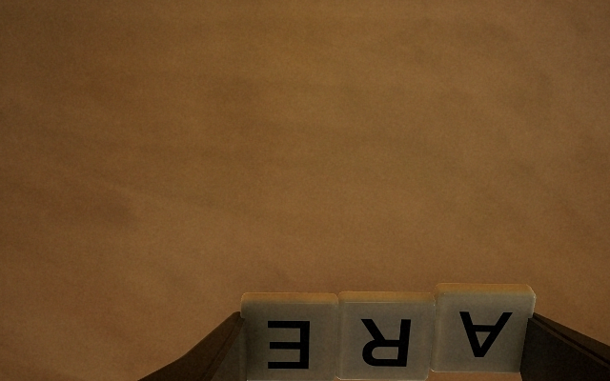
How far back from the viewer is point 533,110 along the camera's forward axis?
0.479 ft

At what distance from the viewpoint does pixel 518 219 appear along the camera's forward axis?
0.160 meters

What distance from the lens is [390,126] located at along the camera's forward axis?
0.483ft

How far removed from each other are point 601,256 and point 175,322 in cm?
12.6

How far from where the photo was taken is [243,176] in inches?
6.03

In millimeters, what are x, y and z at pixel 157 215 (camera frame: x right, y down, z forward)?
(-40, 7, 158)

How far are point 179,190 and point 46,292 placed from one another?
54 millimetres

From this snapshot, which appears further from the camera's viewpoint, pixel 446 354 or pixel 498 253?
pixel 498 253

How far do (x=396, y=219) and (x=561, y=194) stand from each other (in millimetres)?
45

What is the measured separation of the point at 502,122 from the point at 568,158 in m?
0.021

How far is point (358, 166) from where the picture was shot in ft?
0.499

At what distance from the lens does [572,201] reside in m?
0.157

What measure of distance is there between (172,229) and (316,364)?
65mm

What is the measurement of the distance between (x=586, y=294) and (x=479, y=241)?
3.9cm

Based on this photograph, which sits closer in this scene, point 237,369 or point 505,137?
point 237,369

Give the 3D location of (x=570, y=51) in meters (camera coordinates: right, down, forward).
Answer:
(0.064, -0.034, 0.140)

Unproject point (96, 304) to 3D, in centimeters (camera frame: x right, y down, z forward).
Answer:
(-6.2, 3.4, 17.1)

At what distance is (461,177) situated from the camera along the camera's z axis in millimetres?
154

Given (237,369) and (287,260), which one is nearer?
(237,369)

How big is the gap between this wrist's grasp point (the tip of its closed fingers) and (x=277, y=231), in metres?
0.055

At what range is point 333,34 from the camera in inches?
5.40

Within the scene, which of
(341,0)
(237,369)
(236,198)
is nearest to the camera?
(237,369)

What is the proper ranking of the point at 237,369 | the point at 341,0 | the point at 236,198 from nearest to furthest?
the point at 237,369, the point at 341,0, the point at 236,198

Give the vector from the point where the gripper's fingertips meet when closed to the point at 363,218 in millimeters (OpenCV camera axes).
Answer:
(0, -23, 44)

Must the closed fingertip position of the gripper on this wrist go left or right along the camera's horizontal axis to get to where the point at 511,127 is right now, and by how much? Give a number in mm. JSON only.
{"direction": "right", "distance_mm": 37}

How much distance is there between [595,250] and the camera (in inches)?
6.47
